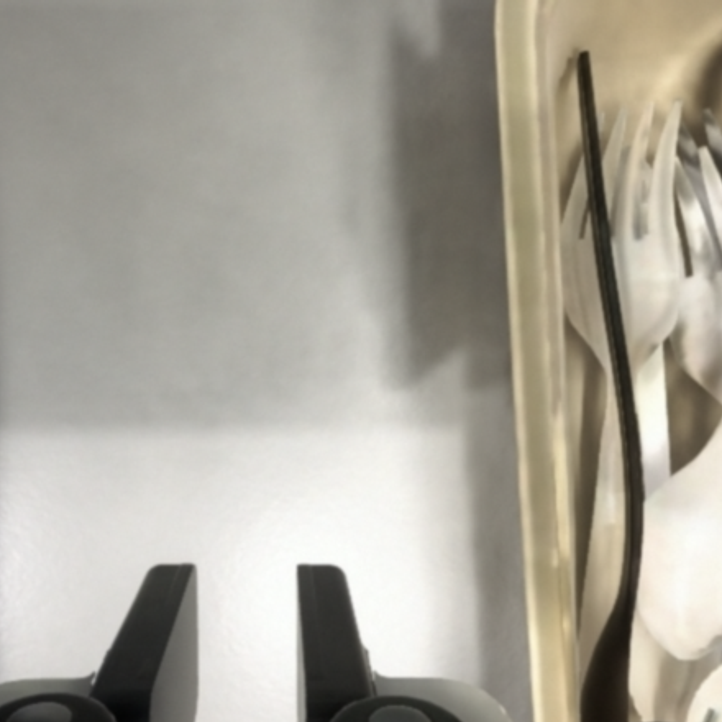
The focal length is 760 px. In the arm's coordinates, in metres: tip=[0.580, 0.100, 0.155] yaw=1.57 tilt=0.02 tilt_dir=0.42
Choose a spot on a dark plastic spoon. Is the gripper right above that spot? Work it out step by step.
Dark plastic spoon: at (594, 717)
Going straight down, the gripper lands at: (260, 486)
Error right in the image ≈ 0.068 m
Error up in the image ≈ -0.038 m
Image right, in the arm's axes = (cos(yaw), sin(yaw)) = (cos(1.57), sin(1.57)) = (0.001, 1.000)
Image up, in the arm's axes = (-sin(yaw), cos(yaw)) = (-1.000, 0.001)
Move = error right × image right + error up × image up = 0.068 × (0.001, 1.000) + (-0.038) × (-1.000, 0.001) = (0.038, 0.068) m
Goal = tip + move = (0.580, 0.100) + (0.038, 0.068) = (0.618, 0.168) m
Distance to move = √(0.038² + 0.068²) = 0.078 m
Lined up (within 0.02 m)? 0.078 ≥ 0.02, so no
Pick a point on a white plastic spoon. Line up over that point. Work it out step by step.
White plastic spoon: at (703, 580)
Going straight down, the gripper lands at: (260, 486)
Error right in the image ≈ 0.097 m
Error up in the image ≈ -0.015 m
Image right, in the arm's axes = (cos(yaw), sin(yaw)) = (cos(1.57), sin(1.57)) = (0.001, 1.000)
Image up, in the arm's axes = (-sin(yaw), cos(yaw)) = (-1.000, 0.001)
Move = error right × image right + error up × image up = 0.097 × (0.001, 1.000) + (-0.015) × (-1.000, 0.001) = (0.015, 0.097) m
Goal = tip + move = (0.580, 0.100) + (0.015, 0.097) = (0.595, 0.197) m
Distance to move = √(0.015² + 0.097²) = 0.098 m
Lined up already (within 0.02 m)? 0.098 ≥ 0.02, so no
